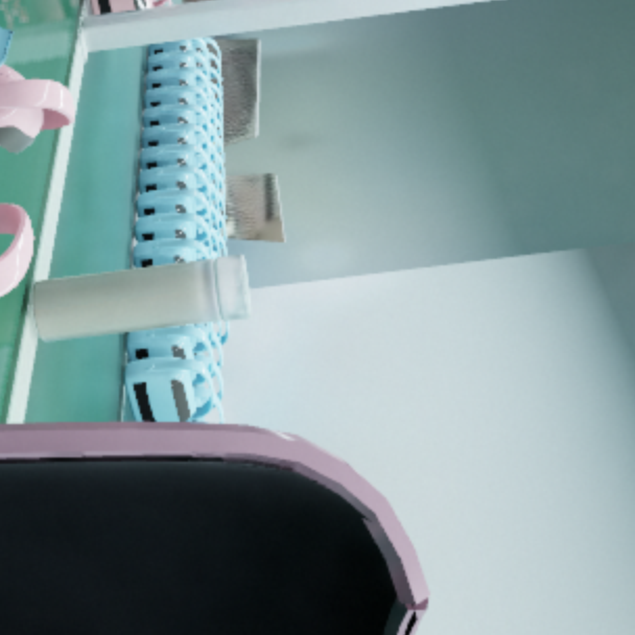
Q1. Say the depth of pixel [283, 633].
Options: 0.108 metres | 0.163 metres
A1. 0.108 metres

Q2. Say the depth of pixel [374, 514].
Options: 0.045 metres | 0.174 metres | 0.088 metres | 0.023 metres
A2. 0.088 metres

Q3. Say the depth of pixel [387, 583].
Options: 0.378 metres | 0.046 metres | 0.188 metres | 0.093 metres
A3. 0.093 metres

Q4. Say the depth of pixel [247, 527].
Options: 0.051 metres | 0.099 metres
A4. 0.099 metres

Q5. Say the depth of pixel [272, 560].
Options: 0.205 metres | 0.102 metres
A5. 0.102 metres

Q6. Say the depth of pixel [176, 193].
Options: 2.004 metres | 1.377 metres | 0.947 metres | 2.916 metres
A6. 2.004 metres

